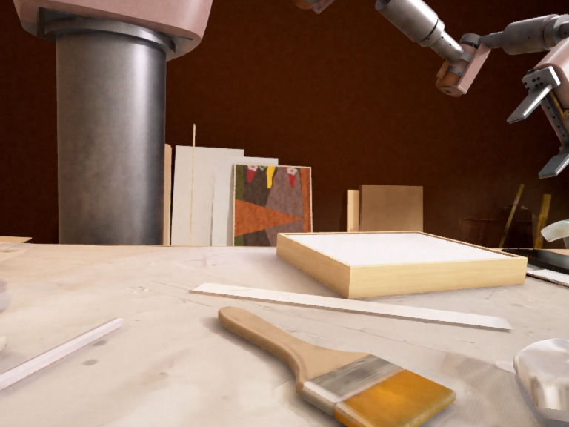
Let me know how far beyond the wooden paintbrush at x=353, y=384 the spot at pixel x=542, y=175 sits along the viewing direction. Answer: about 333 millimeters
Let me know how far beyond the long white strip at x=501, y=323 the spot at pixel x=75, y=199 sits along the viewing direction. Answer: about 280 millimeters
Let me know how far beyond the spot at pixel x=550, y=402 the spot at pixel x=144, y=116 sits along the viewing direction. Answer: about 419 millimeters
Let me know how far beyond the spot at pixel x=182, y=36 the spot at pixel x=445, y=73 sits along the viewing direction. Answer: about 298 millimeters
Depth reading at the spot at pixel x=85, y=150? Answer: about 578 millimeters
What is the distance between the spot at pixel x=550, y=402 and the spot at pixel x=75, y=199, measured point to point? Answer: about 592 millimeters
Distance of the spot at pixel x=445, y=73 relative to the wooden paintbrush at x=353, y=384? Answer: about 878 millimeters
